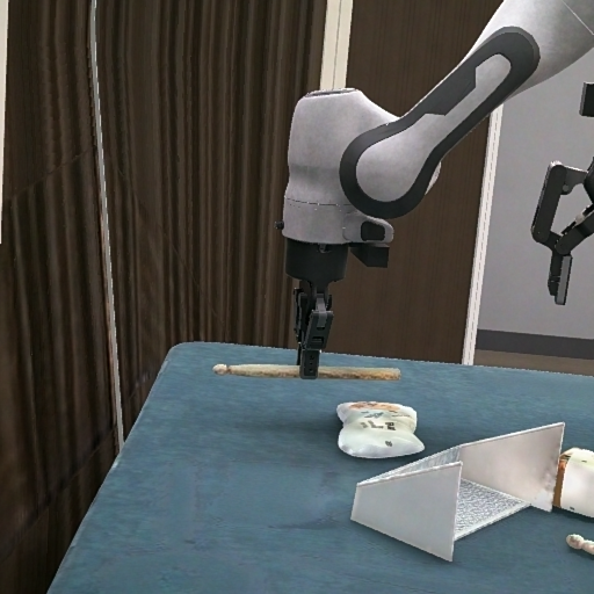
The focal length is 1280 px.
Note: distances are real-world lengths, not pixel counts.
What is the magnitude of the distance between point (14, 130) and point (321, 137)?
48.0cm

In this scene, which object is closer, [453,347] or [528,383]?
[528,383]

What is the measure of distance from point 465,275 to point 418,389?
0.929 metres

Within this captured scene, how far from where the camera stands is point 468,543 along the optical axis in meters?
1.278

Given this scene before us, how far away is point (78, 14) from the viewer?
1.756 m

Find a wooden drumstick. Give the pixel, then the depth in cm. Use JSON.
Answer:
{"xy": [340, 374], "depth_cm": 157.9}

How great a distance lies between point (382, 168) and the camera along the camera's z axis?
137.7cm

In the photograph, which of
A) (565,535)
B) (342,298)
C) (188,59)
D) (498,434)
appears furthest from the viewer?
(342,298)

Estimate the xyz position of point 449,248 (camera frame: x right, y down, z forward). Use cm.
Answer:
(31.3, -9.9, 261.9)

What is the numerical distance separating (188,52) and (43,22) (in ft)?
1.064

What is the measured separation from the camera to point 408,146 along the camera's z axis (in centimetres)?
137.6

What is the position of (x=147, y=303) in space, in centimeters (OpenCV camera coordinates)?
(-23.1, 1.0, 198.3)

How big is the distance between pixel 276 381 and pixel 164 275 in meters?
0.331

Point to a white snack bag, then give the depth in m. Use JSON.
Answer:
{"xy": [377, 421], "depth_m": 1.546}

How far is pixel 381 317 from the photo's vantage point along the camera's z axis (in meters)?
2.489

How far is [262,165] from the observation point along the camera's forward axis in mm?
2164

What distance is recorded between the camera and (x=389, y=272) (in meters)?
2.480

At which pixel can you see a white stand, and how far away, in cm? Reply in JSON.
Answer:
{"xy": [442, 491], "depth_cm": 122.5}

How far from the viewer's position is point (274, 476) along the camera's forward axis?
4.648 feet
